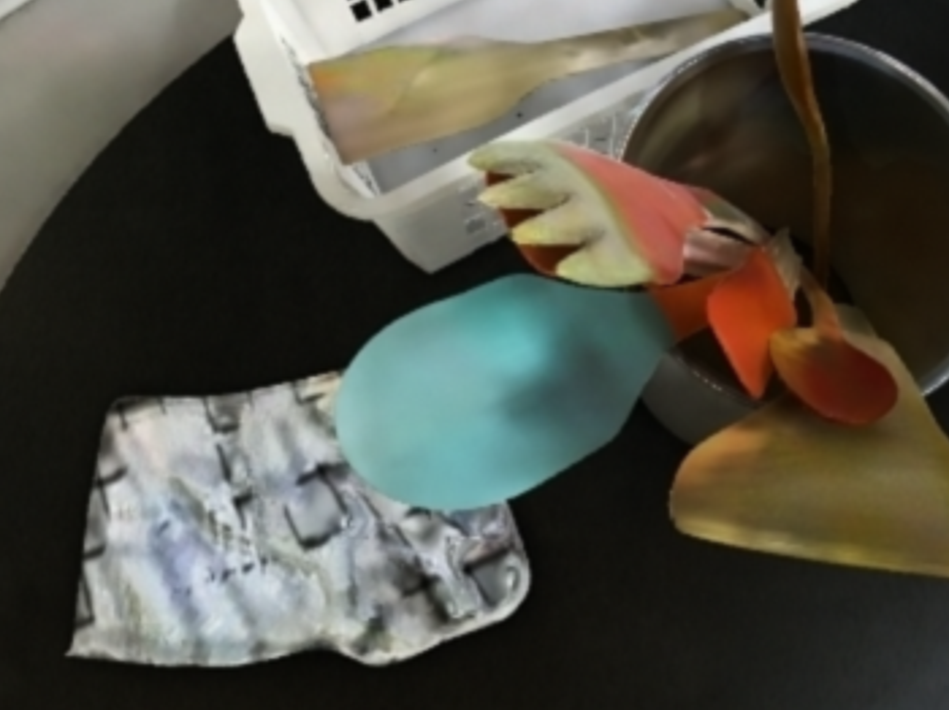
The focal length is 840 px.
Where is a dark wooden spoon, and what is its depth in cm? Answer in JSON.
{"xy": [793, 82], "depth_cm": 26.6}
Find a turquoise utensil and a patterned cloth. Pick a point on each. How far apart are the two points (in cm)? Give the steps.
Turquoise utensil: at (521, 342), depth ≈ 21.5 cm
Patterned cloth: at (199, 508), depth ≈ 39.9 cm
Difference in the image plane ≈ 19.3 cm
Depth difference = 39.9 − 21.5 = 18.4 cm
Straight-line distance = √(difference in the image plane² + depth difference²) = √(19.3² + 18.4²) = 26.7 cm
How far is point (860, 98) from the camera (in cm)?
30.7
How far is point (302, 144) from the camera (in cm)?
34.6
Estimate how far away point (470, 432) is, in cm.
19.8
